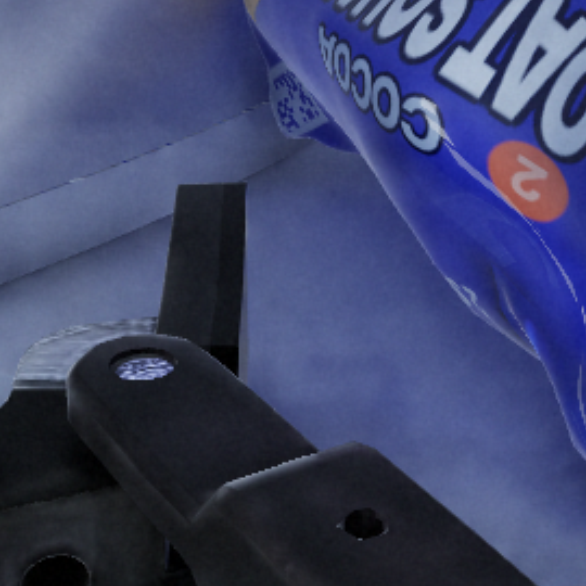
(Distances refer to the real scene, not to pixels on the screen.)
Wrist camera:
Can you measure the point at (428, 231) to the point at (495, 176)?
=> 1.6 cm
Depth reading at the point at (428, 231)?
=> 15.8 cm
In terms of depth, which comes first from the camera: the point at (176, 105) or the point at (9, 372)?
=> The point at (9, 372)
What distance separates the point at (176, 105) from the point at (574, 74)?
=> 8.6 cm
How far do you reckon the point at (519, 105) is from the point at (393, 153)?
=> 1.6 cm
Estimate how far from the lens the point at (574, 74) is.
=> 14.3 cm
